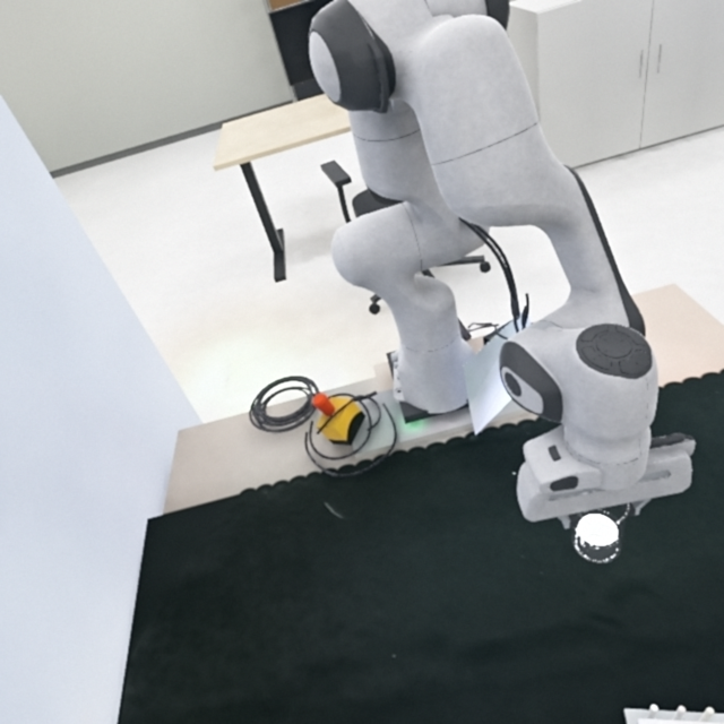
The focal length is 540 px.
- If you measured straight from the spot at <665, 459> to the emergency stop box at <343, 422> with a ruler, what would you get?
- It comes to 55.3 cm.
- Relative to the camera, is the spot at <266, 570> farther off than the spot at <698, 658>? (yes/no)
- yes
- Please tell me whether the spot at <410, 88> or the emergency stop box at <343, 422> is farther from the camera.
- I think the emergency stop box at <343, 422>.
- Can you tell how far the spot at <665, 459> is from the camera?
- I'd estimate 61.7 cm.
- Estimate depth: the spot at <705, 388>.
- Somewhere near 95.5 cm.
- In the actual world, the spot at <705, 388> is how far from the spot at <266, 570>?
- Looks like 82.3 cm.
- Give the depth of the spot at <341, 170> relative to the camera.
- It's 225.7 cm away.
